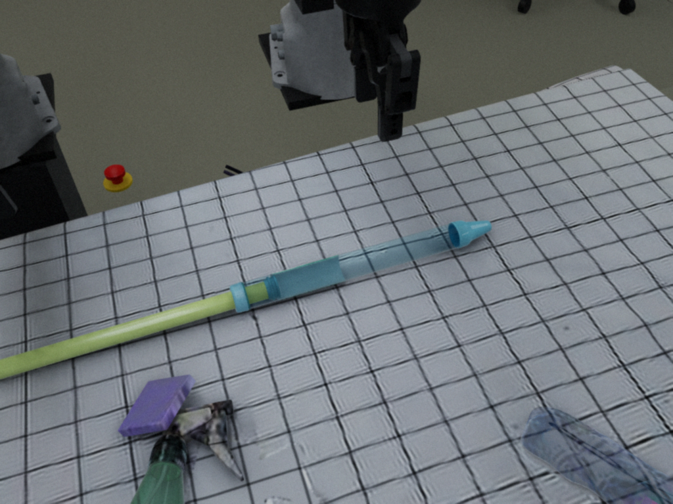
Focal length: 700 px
What is the distance between the camera and the purple square block seen at (x=159, y=413), in m? Digits only. Answer: 0.644
Find the distance between the translucent blue plastic container seen at (x=578, y=453) and the camera. Answer in m. Digits only. Answer: 0.622
Is the camera more than 1 m away from the surface at (x=217, y=305)? True or false? Answer: false
